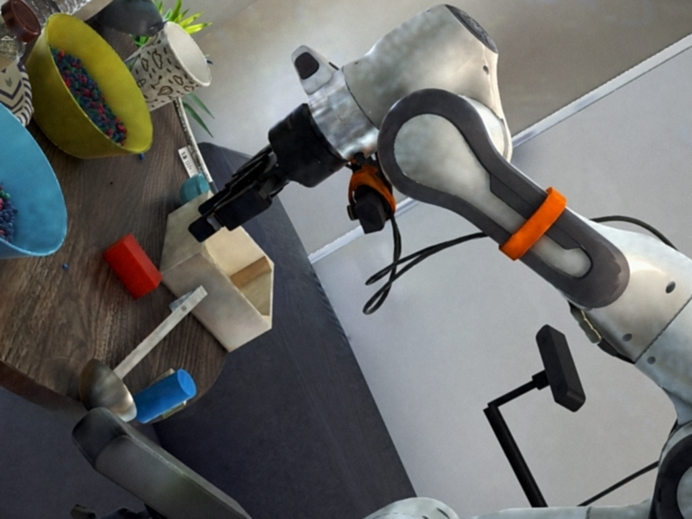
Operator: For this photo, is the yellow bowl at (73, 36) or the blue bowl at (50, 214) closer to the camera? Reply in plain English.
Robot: The blue bowl is closest.
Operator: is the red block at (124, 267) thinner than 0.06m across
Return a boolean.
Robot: true
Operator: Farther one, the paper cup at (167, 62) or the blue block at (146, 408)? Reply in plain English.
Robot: Farther: the paper cup
